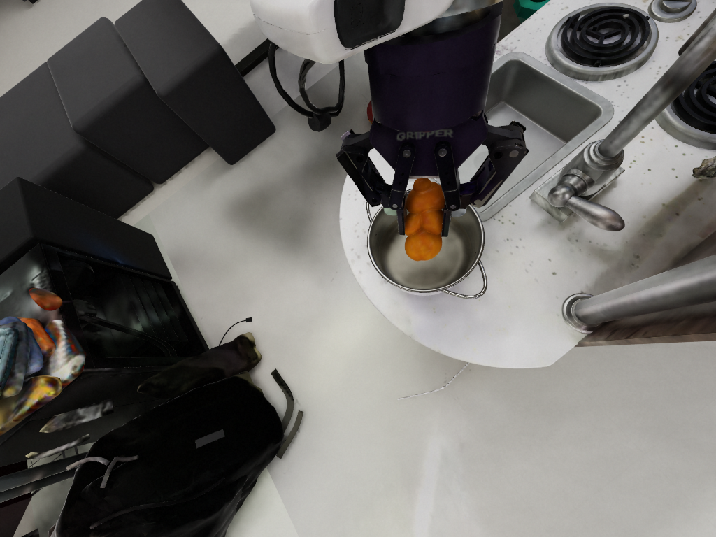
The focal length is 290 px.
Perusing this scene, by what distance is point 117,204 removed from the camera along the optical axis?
128.0 centimetres

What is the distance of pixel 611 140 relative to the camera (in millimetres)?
279

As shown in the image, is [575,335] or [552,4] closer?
[575,335]

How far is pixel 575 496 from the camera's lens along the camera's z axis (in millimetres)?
712

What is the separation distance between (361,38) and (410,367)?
87.8 cm

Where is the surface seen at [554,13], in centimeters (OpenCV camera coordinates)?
(30.7, -39.9, 44.9)

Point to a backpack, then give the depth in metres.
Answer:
(149, 463), 0.636 metres

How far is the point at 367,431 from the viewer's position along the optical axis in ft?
2.813

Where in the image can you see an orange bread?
(428, 242)

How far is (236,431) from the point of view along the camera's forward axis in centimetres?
77.0

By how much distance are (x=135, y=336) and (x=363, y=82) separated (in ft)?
4.213

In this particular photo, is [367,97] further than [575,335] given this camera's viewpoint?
Yes

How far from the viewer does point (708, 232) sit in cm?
32.1

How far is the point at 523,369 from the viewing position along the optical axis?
2.667ft

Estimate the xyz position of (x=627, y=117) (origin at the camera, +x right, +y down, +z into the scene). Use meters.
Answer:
(0.241, -0.135, 0.256)

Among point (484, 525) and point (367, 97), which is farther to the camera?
point (367, 97)

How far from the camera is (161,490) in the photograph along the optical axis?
2.045ft

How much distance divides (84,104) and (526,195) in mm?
1448

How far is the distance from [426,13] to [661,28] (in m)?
0.541

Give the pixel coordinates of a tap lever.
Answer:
(612, 220)

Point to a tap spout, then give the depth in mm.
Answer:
(622,134), 267 mm
